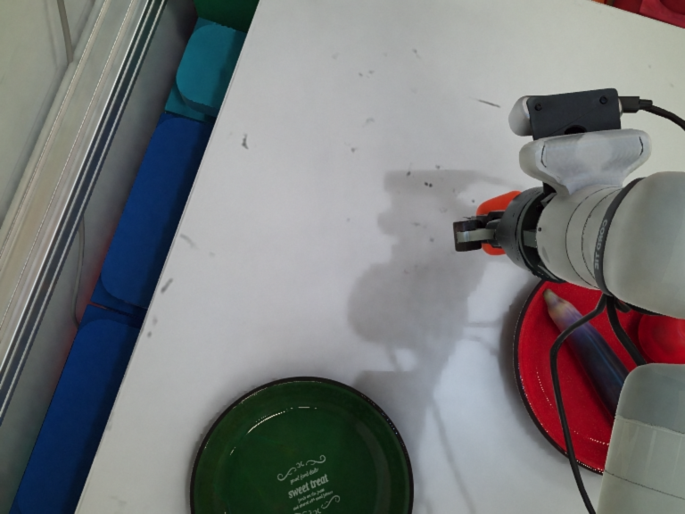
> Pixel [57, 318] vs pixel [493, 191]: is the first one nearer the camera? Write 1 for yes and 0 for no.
0
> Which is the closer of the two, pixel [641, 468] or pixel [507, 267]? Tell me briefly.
The nearer one is pixel [641, 468].
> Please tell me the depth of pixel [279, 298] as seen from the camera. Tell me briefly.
Depth: 79.2 centimeters.
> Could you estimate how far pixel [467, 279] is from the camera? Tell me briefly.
Estimated at 80.6 centimeters.
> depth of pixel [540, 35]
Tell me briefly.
Pixel [540, 35] sits about 86.5 centimeters away.
